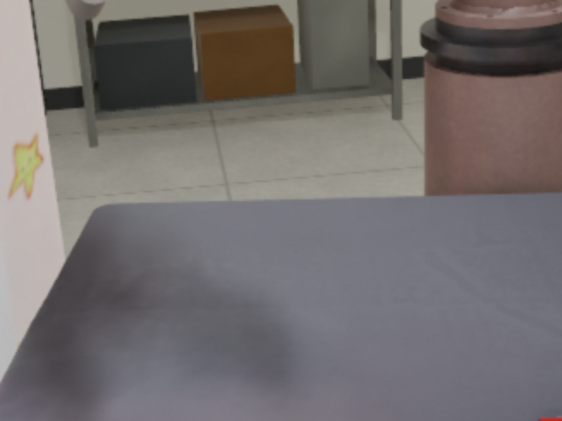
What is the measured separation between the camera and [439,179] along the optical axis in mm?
1109

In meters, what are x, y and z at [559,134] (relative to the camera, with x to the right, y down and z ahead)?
(0.267, -0.073, 1.060)

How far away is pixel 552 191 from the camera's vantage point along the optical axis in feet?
3.545

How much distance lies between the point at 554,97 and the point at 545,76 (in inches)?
0.95

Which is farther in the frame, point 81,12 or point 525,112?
point 525,112

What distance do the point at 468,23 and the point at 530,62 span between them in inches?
2.69

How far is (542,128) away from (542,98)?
0.096 feet

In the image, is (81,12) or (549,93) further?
(549,93)

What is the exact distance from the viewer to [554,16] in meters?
1.023

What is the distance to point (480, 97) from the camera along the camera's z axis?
41.00 inches

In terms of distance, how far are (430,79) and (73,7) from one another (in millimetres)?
580

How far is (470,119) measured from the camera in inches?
41.55

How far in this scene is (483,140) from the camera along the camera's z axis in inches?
41.60

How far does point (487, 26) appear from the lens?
3.359ft

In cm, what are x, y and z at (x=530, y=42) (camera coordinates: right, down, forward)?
(23.2, -15.8, 102.5)

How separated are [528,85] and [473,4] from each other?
0.094 meters

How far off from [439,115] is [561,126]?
115mm

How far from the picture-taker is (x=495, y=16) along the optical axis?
1.026 metres

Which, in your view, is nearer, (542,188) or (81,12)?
(81,12)

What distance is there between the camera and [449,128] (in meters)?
1.075

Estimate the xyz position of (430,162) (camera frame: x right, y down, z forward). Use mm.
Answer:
(152, -49, 1119)
